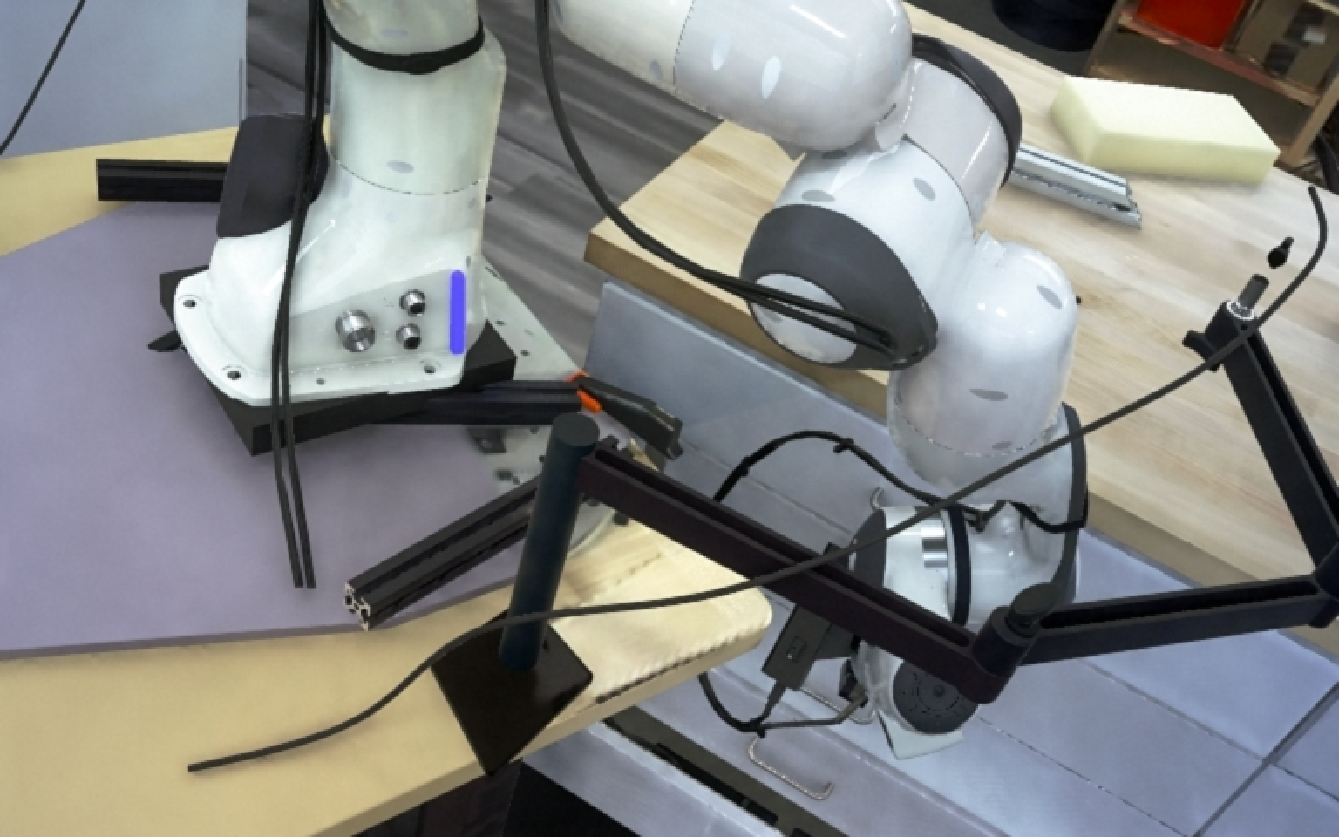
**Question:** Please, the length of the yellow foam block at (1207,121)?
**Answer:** 27 cm.

